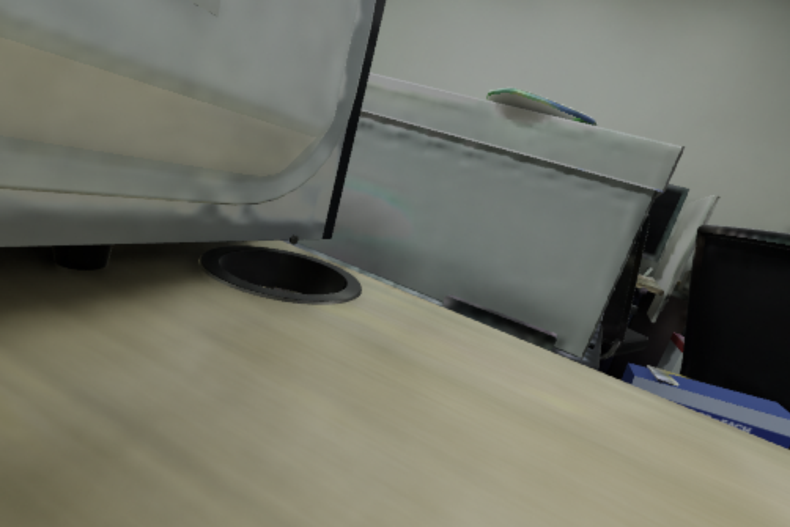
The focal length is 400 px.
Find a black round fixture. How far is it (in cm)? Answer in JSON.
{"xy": [318, 287], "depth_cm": 29.0}
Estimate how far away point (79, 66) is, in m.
0.108
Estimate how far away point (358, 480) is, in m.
0.110
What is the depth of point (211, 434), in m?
0.110
